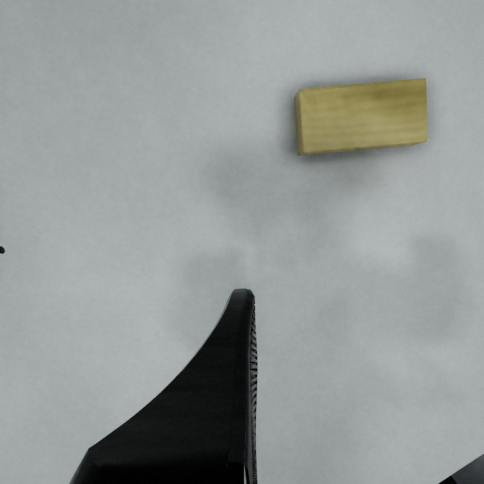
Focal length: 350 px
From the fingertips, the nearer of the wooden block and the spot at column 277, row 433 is the wooden block.
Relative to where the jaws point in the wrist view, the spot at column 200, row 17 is 91 mm up.
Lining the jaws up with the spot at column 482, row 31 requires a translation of 69 mm right and 86 mm up.
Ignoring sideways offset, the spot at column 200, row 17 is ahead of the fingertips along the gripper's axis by 100 mm.
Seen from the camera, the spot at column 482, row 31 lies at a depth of 168 mm.
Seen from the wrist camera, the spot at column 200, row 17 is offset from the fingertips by 67 mm left.
